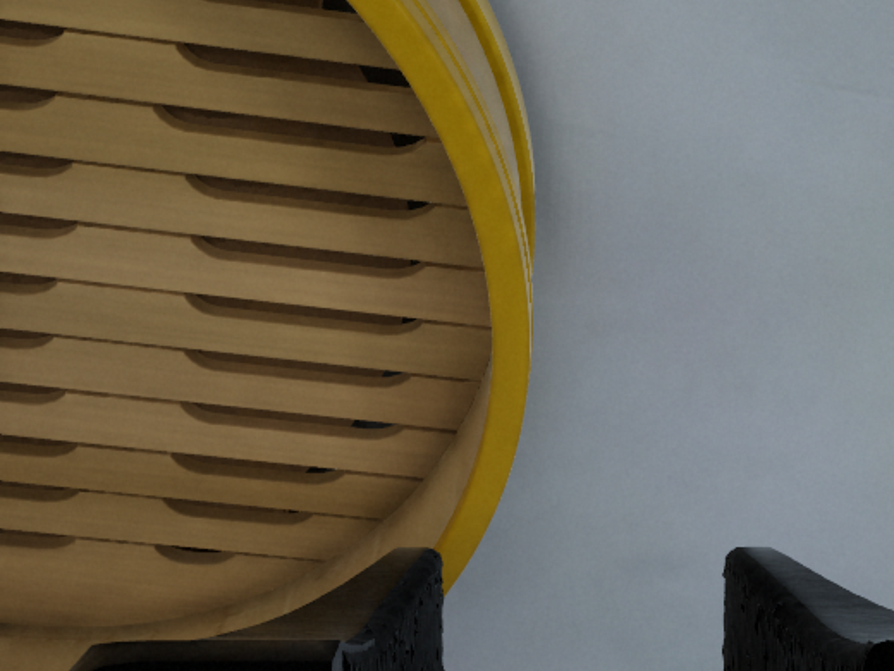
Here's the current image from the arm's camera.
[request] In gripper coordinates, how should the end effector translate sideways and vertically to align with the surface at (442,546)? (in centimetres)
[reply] left by 2.4 centimeters; down by 1.2 centimeters
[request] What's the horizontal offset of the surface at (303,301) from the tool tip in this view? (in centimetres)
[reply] left by 5.5 centimeters
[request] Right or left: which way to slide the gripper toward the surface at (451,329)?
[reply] left
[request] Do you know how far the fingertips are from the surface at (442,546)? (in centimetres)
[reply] 6.9 centimeters
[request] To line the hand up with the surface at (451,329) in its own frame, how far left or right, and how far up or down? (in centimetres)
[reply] left by 2.5 centimeters; up by 2.4 centimeters
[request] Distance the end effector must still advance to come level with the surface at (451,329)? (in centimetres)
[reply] 9.0 centimeters
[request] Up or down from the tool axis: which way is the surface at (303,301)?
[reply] up
